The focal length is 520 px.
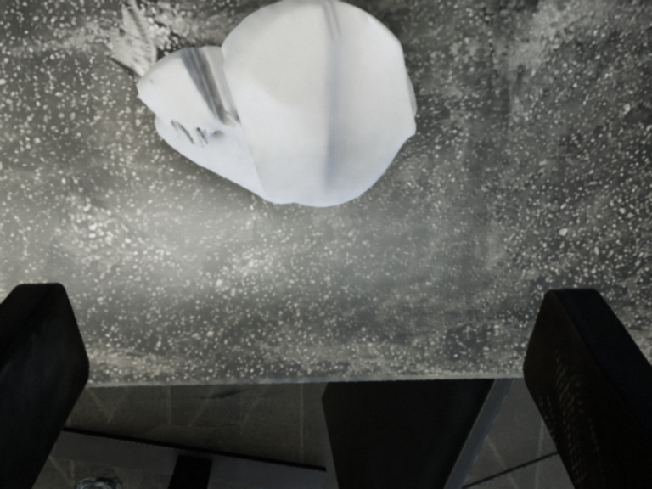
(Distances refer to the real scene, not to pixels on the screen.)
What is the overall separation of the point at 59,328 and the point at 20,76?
0.252 meters

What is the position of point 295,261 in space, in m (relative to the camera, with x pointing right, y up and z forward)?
(-0.018, -0.010, 0.314)

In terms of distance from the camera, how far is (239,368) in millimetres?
323

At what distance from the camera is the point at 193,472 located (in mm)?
1171

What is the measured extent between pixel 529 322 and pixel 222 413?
105.0 centimetres

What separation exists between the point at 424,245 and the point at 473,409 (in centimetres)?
31.4

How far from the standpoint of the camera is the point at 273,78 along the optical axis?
166 millimetres

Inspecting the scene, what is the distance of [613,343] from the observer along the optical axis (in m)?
0.072

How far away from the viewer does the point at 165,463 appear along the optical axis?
1226mm

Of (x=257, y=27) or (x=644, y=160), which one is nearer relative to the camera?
(x=257, y=27)

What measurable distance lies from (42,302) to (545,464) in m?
1.539

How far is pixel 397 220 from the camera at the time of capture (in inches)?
12.41

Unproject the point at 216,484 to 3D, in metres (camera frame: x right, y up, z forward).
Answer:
(-0.272, -0.593, 1.285)

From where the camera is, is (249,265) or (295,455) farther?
(295,455)

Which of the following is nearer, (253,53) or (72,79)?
(253,53)

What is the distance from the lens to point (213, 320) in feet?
1.034

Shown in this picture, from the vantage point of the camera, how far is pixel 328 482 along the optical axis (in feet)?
4.312
